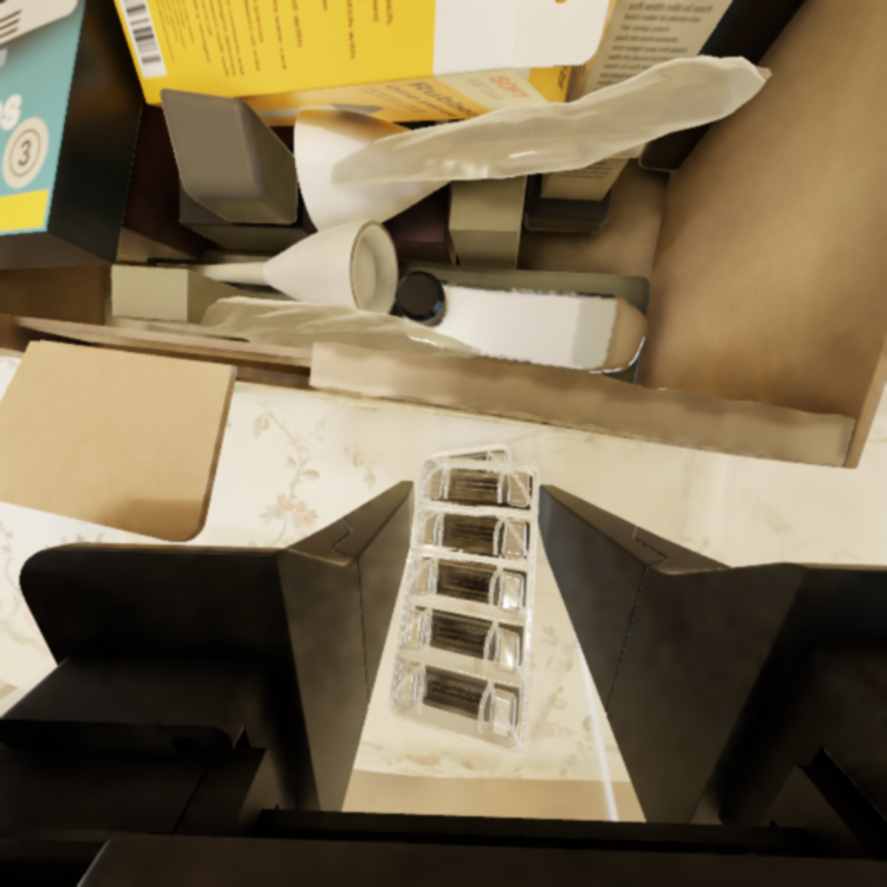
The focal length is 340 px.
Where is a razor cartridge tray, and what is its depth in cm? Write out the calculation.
Pixel: (456, 665)
Opposite edges: (402, 600), (533, 609)
Span in pixels = √((533 − 402)² + (609 − 600)²) = 131 px
Real span ≈ 3.8 cm
Depth = focal length × real span / span in pixels = 340 × 3.8 / 131 = 9.9 cm
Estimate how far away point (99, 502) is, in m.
0.069
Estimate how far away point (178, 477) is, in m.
0.069
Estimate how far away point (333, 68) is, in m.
0.079
